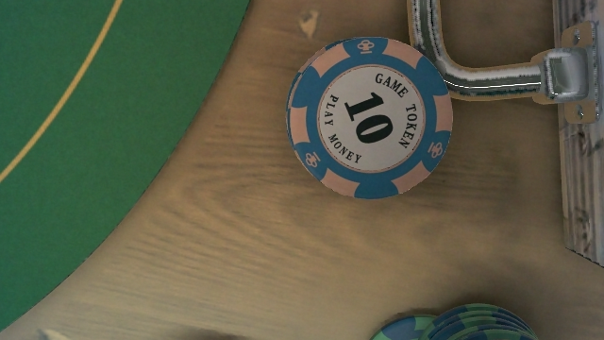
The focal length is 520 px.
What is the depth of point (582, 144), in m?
0.142
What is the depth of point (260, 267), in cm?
16.5
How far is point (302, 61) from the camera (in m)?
0.158
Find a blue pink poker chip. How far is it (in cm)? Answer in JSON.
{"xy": [358, 130], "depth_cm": 12.7}
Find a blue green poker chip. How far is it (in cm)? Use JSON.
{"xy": [462, 310], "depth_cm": 15.5}
